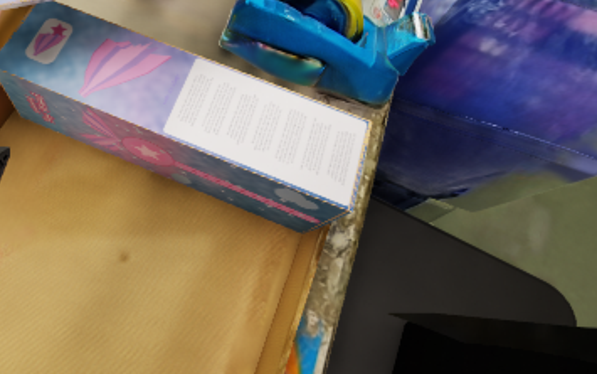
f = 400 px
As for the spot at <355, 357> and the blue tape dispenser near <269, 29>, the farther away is the spot at <355, 357>.
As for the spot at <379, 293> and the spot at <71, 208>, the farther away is the spot at <379, 293>.
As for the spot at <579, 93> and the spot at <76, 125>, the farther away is the spot at <579, 93>.
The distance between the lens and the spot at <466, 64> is 67 cm.
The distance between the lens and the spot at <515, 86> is 71 cm.
